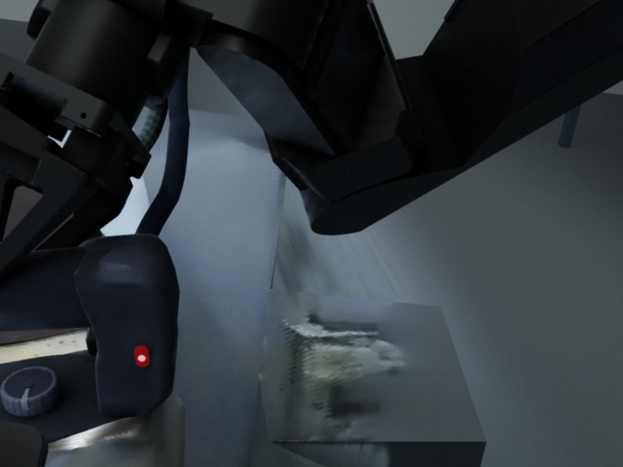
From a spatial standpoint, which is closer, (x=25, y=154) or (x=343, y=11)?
(x=25, y=154)

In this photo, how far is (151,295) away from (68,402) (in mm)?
81

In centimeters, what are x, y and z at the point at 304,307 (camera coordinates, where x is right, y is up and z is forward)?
(-1.0, -10.9, 154.8)

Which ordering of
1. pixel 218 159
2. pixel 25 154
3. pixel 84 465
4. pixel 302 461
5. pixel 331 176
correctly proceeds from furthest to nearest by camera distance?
pixel 218 159, pixel 302 461, pixel 331 176, pixel 84 465, pixel 25 154

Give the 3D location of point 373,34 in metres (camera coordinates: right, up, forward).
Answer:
(0.034, 0.108, 0.571)

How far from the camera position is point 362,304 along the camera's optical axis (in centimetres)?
159.3

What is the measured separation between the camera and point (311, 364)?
139.3cm

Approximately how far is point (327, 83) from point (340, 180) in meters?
0.133

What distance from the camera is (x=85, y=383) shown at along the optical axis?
505 millimetres

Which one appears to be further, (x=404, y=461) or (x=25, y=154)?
(x=404, y=461)

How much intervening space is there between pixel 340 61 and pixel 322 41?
0.024 m

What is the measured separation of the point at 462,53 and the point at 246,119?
170.7 cm

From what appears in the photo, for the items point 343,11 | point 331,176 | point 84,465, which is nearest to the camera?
point 84,465

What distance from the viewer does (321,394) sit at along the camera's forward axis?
132.6cm

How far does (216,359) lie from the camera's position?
133.2cm

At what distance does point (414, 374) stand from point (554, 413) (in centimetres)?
98.2

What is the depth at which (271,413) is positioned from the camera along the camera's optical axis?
1.270 metres

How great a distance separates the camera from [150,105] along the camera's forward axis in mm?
511

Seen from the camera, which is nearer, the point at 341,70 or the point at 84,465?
the point at 84,465

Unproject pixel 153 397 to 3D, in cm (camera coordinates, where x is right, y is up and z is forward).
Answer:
(-7.2, -7.5, 47.7)

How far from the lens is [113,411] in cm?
48.0

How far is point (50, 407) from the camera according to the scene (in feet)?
1.602

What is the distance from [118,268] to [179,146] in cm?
10.7
